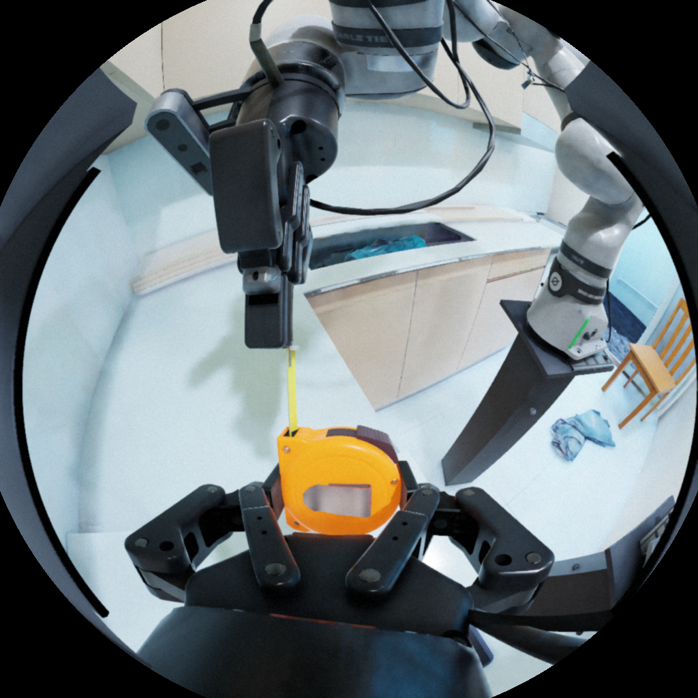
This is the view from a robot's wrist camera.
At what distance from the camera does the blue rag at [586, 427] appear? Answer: About 1.075 m from the camera.
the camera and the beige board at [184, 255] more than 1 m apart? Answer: Nope.
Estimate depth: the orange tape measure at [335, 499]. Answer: 0.119 m or so.
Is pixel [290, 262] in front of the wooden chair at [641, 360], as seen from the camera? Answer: Yep.
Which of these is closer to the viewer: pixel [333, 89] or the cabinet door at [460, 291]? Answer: The nearer one is pixel [333, 89].
